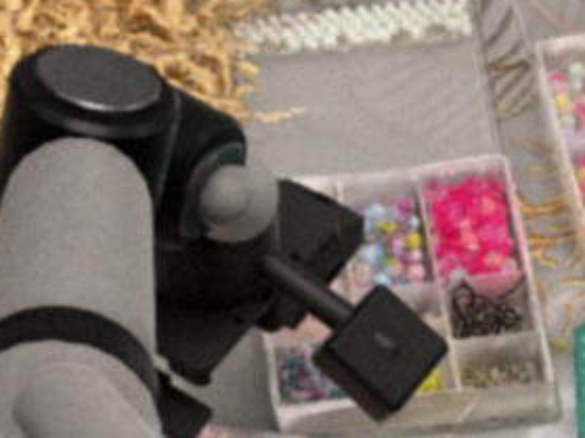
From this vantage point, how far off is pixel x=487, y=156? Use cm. 129.6 centimeters or so.
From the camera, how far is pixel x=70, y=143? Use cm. Roughly 90.0 centimeters.
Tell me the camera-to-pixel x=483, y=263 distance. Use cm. Roughly 126.8 centimeters from the viewpoint.
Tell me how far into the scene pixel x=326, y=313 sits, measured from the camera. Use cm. About 105.6 centimeters.
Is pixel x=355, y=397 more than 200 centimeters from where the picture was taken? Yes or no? No
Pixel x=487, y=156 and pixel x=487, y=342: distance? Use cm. Roughly 11.2 centimeters.
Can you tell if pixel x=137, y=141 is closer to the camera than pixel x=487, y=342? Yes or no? Yes
